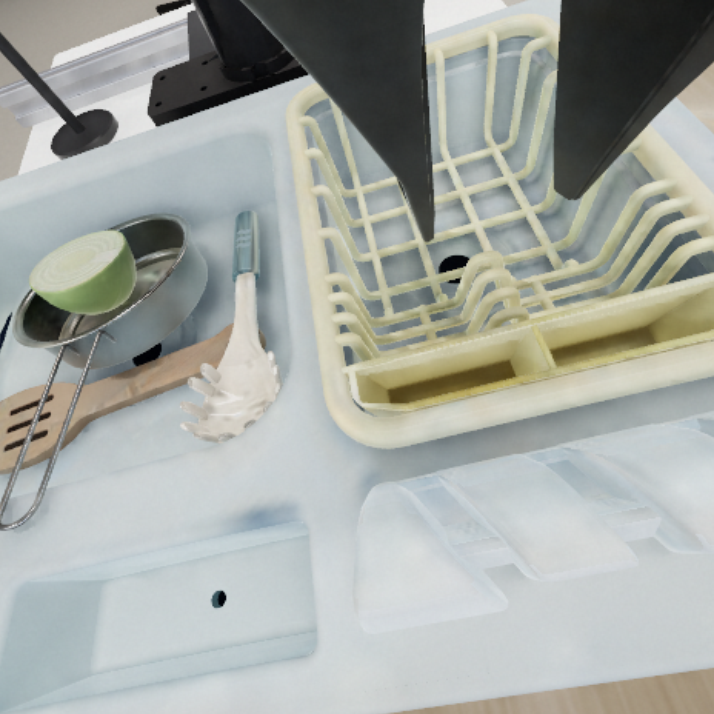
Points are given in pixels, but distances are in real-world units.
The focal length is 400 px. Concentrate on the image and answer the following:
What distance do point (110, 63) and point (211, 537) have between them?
53.7 cm

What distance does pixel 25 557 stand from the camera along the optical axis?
13.2 cm

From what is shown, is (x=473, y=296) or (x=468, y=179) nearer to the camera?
(x=473, y=296)

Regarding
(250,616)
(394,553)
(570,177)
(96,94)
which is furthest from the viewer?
(96,94)

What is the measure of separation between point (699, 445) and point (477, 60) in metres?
0.20

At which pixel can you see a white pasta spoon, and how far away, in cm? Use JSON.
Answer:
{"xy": [234, 377], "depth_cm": 17.2}

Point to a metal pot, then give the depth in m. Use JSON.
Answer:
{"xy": [165, 250], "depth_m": 0.253}

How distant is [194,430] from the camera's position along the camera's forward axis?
0.15 meters

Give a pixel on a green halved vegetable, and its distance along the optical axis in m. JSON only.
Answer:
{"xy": [80, 277], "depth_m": 0.199}

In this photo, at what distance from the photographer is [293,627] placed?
14.3cm

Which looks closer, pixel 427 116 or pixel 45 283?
pixel 427 116

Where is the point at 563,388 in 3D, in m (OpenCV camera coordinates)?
(0.055, 0.007, 0.109)

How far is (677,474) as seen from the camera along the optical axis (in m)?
0.09

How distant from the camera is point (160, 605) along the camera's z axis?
155 millimetres

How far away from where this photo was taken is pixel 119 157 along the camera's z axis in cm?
21.7

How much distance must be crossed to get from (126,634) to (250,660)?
6.9cm

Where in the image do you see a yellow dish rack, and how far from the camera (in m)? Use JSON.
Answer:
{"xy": [537, 348], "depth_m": 0.119}

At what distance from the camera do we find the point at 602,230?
16.9 cm

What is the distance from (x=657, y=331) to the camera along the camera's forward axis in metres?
0.14

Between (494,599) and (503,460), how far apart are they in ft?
0.10

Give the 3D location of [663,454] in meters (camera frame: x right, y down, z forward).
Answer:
(0.066, 0.020, 0.089)
